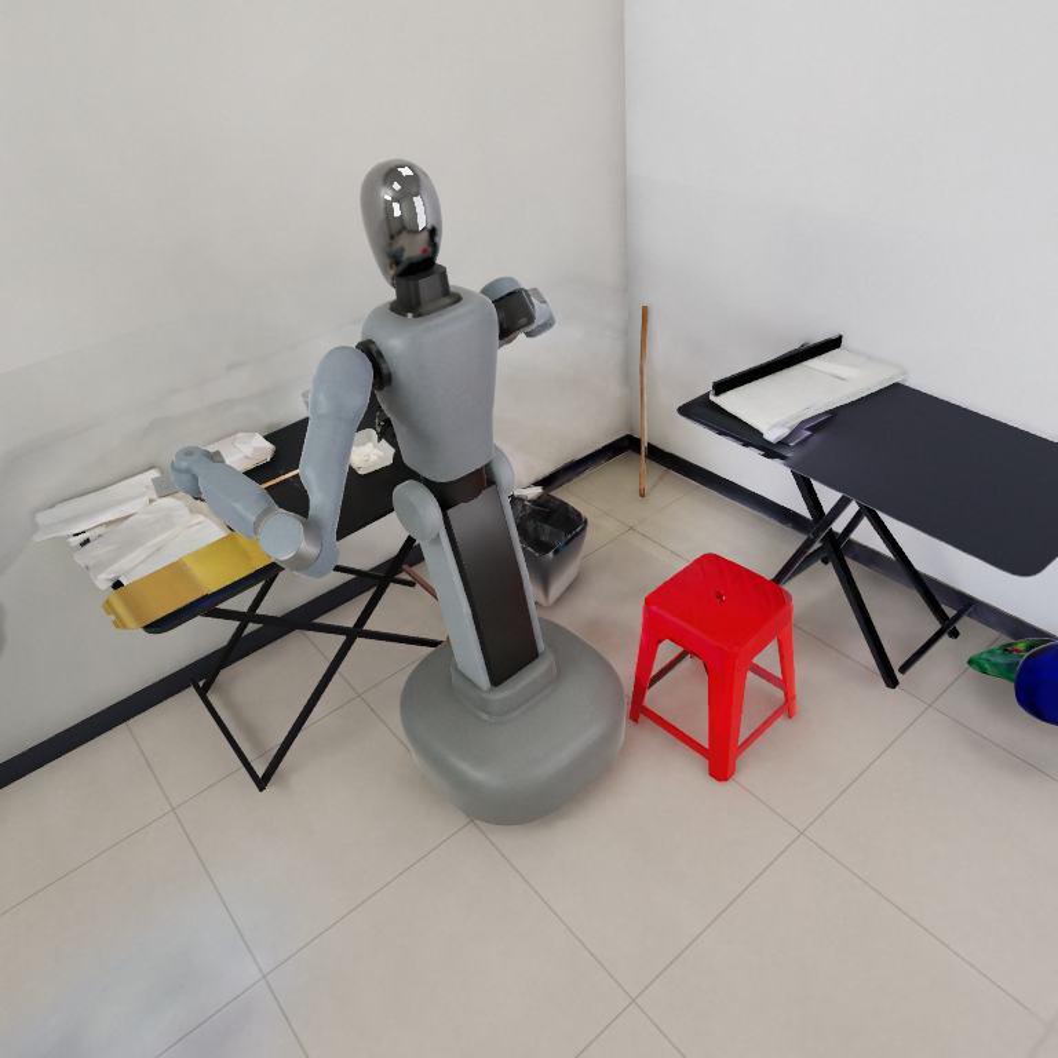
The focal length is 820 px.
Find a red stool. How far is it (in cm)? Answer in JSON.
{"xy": [723, 644], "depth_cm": 197.2}
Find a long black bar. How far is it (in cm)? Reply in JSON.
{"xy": [794, 358], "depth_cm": 244.0}
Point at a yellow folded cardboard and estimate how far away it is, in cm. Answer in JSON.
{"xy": [142, 604], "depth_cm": 179.9}
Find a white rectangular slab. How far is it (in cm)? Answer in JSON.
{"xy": [781, 409], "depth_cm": 225.9}
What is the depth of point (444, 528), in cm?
184.5
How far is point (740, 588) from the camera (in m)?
2.123
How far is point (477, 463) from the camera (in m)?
1.800
